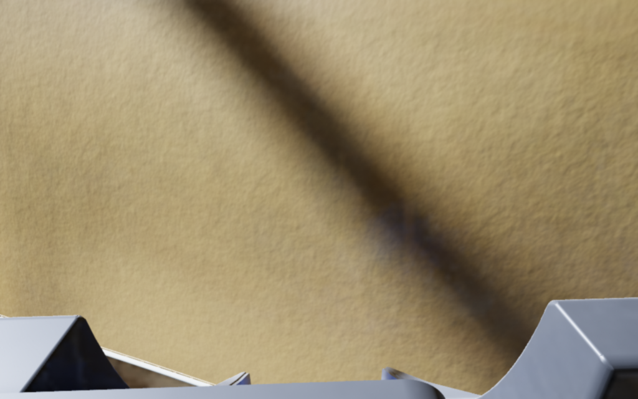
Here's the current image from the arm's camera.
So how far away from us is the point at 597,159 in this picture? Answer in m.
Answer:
About 0.156 m.
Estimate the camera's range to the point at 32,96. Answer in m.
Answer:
Around 0.221 m.
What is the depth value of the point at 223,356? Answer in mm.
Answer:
It's about 225 mm away.
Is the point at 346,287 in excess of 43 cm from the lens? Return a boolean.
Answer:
False
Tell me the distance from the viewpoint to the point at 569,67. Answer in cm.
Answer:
Approximately 15.1 cm.
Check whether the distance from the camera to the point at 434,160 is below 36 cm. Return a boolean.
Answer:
True
